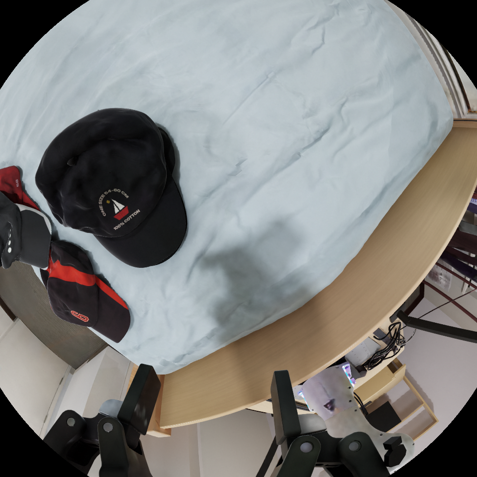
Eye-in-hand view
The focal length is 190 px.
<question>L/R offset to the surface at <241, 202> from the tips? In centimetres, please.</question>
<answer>right 1.8 cm</answer>
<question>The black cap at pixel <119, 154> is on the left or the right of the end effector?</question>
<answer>left</answer>
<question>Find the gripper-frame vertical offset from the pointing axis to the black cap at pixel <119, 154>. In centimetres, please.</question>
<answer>up 14.4 cm</answer>
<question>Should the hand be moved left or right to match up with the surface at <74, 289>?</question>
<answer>left</answer>
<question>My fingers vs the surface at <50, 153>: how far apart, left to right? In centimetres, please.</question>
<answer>left 20.4 cm</answer>
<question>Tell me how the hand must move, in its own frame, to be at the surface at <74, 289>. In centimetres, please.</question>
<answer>left 31.2 cm, down 7.6 cm, forward 17.5 cm</answer>
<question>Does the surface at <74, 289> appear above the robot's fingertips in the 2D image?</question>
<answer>yes</answer>
